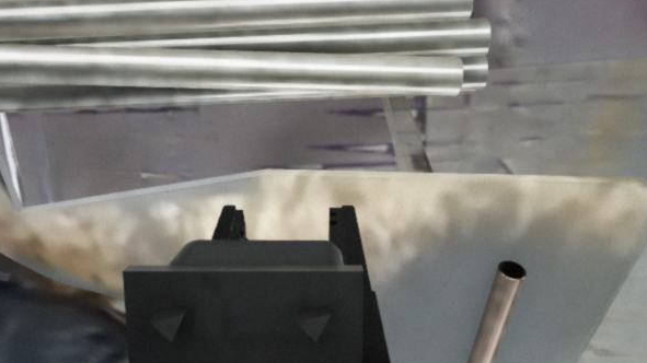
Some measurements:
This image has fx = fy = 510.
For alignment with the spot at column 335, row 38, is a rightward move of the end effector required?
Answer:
yes
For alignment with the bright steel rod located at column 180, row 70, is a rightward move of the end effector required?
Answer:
no
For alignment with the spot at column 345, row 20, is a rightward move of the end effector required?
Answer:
yes
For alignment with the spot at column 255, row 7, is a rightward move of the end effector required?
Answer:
no
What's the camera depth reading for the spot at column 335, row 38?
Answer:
19.0 cm
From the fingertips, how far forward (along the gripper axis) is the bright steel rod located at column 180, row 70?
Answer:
5.3 cm
